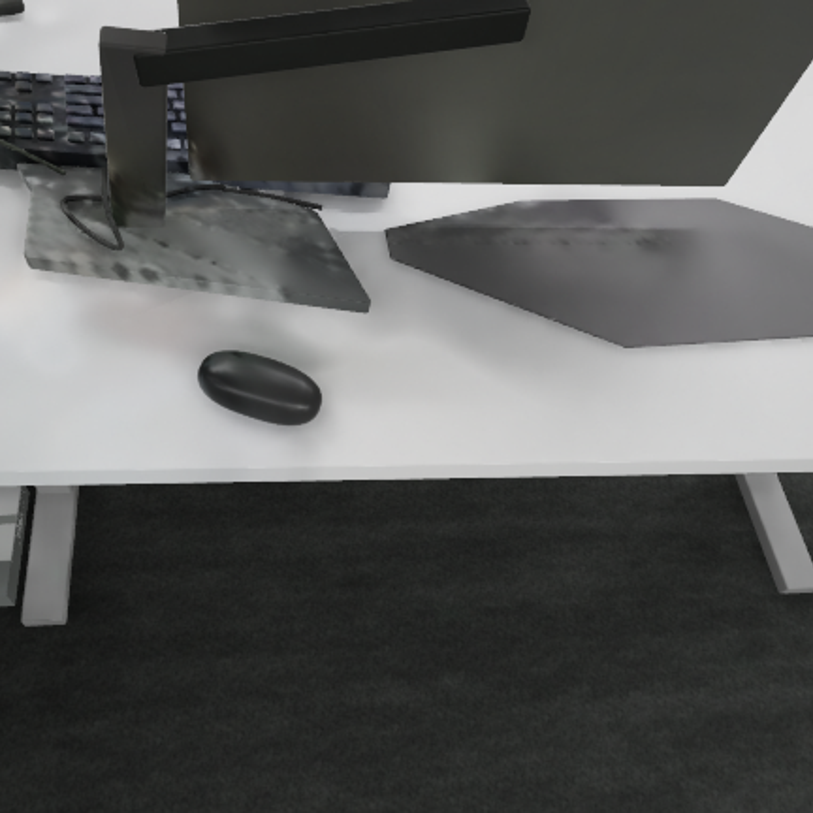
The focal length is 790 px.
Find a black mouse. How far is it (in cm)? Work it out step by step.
Location: (236, 386)
Edges: (199, 367), (319, 407)
Span in the image = √((319 − 199)² + (407 − 367)²) = 126 px
Real span ≈ 10.7 cm
Distance = focal length × real span ÷ span in the image = 790 × 10.7 ÷ 126 = 67.1 cm
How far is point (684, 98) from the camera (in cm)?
70.7
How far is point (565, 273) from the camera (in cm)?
78.8
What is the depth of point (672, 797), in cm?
127.9
